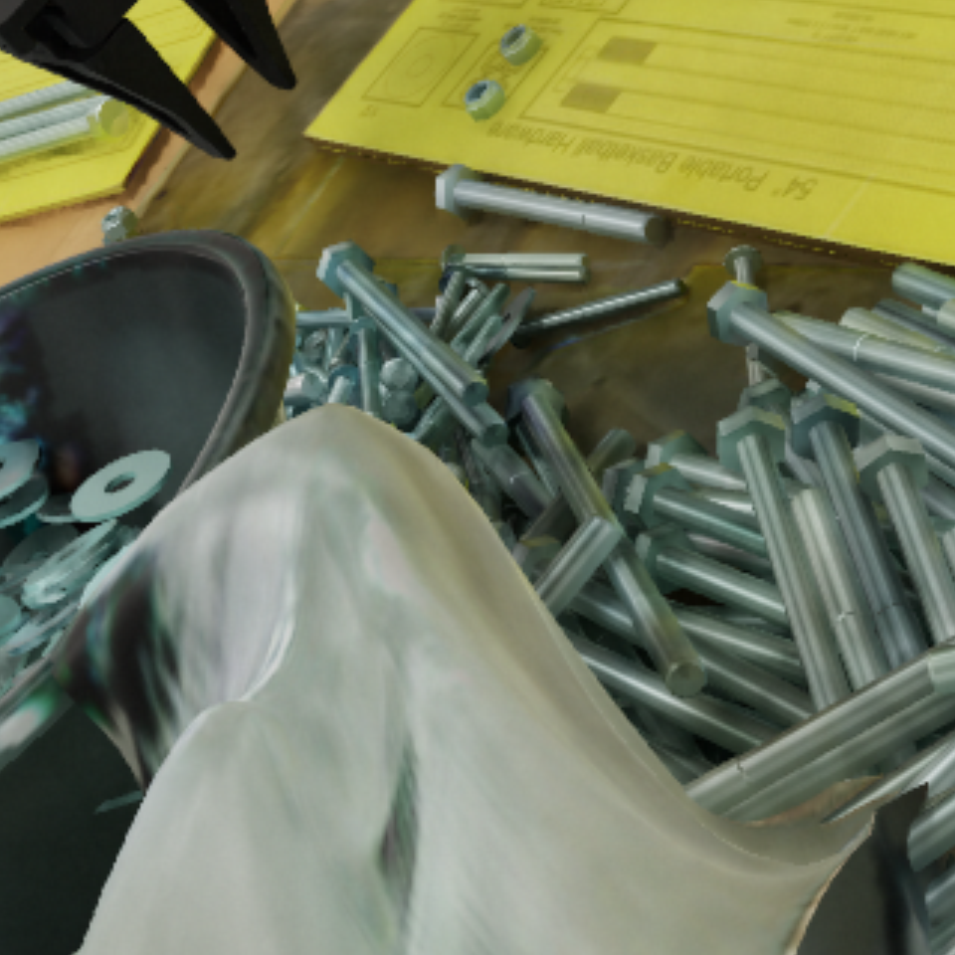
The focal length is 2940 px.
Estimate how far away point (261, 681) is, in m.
0.577
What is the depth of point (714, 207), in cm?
87.6
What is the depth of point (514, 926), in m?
0.516
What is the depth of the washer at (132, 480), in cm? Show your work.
Actual size ≈ 3.0 cm
Opposite edges: (72, 511), (172, 461)
Size in pixels = √((172 − 72)² + (511 − 461)²) = 112 px
Distance from the camera = focal length × actual size / size in pixels = 2940 × 3.0 / 112 = 78.8 cm
